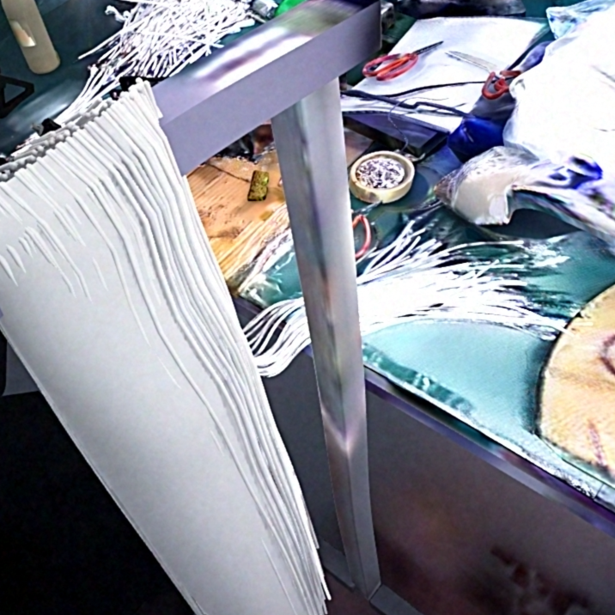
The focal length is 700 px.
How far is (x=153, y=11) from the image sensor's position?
140.4 centimetres

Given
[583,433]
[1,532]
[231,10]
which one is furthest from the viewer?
[231,10]

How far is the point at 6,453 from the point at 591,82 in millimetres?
1263

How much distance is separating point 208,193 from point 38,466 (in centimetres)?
71.1

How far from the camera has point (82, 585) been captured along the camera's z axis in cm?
123.0

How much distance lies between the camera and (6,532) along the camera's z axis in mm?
1316

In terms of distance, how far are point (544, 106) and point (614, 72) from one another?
118mm

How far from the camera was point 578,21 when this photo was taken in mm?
1080

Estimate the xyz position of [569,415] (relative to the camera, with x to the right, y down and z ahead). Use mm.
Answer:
(286, 118, 772)

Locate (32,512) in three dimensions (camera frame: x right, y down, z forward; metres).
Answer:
(-0.539, 0.401, 1.338)

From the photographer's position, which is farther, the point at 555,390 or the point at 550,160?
the point at 550,160

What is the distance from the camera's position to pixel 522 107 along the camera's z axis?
0.960 meters

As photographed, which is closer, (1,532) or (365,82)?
(365,82)

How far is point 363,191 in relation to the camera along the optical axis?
1.035 metres

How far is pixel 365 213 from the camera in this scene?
101.7cm

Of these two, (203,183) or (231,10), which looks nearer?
(203,183)

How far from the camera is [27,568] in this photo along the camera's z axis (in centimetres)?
126.3

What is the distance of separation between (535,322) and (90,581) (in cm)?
90.1

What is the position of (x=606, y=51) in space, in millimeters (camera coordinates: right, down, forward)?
(404, -346, 988)

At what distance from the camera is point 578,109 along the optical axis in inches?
36.78

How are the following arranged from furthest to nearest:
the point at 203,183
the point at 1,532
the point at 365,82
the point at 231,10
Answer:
the point at 231,10 → the point at 1,532 → the point at 365,82 → the point at 203,183

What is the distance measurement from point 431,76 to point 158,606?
1.024m

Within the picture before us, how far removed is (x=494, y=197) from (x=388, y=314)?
0.208 metres
